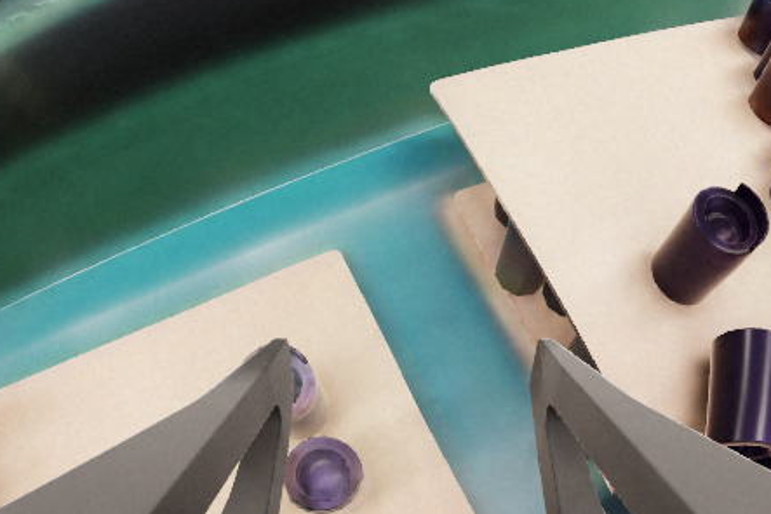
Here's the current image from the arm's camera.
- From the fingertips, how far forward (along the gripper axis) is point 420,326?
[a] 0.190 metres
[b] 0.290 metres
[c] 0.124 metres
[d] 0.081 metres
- c
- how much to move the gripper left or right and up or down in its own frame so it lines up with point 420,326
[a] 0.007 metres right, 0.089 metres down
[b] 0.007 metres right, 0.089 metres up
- a
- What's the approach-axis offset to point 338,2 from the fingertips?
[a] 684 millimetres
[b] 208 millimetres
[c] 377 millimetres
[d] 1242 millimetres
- c
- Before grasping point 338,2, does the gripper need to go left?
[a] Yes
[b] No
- a
